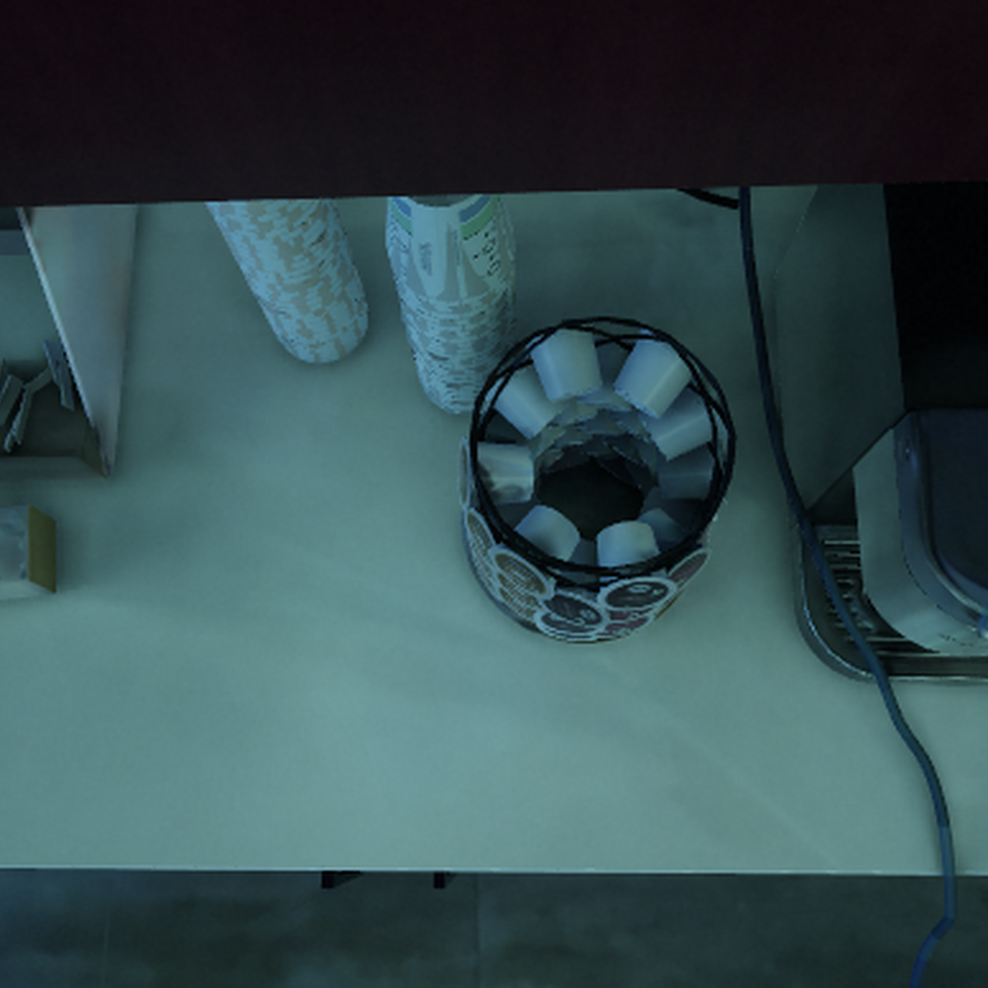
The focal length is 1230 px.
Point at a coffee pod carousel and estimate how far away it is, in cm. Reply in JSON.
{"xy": [583, 488], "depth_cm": 101.0}
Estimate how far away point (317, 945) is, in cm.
171.9
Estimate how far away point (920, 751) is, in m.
0.912
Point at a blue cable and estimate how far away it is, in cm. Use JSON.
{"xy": [948, 884], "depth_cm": 90.7}
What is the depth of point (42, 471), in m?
1.029
